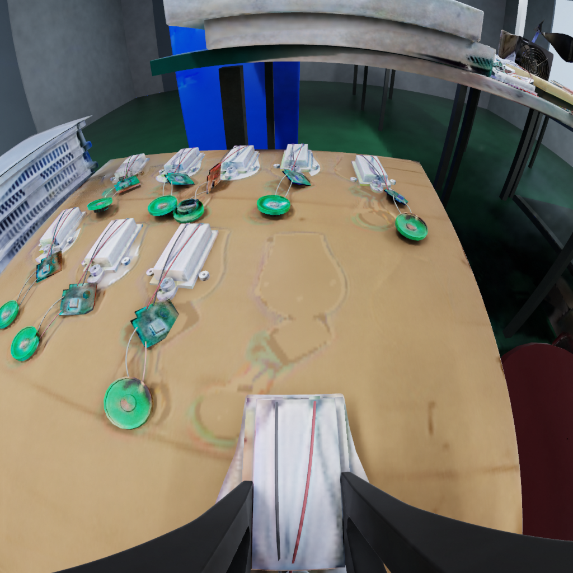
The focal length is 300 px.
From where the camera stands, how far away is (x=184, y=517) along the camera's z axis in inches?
3.86

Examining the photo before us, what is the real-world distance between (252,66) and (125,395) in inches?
50.36

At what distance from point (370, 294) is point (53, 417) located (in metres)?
0.21

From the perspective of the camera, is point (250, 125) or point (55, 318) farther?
point (250, 125)

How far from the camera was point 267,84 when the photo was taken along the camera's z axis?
37.00 inches

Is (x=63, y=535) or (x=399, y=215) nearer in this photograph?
(x=63, y=535)

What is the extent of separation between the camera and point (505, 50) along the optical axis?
0.41 meters

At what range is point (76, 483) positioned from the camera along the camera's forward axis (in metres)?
0.10

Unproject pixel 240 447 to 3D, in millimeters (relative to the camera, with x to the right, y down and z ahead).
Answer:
(-16, 55, 90)

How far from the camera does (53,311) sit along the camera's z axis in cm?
17.7

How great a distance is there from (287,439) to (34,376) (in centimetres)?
17.8

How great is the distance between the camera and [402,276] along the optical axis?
0.649ft

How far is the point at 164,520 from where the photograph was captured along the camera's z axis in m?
0.10

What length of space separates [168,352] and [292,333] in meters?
0.07

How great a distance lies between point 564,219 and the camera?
1.14 m

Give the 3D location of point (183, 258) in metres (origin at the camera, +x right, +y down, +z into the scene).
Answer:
(-0.071, -0.019, 0.195)

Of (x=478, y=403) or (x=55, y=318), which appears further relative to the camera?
(x=55, y=318)
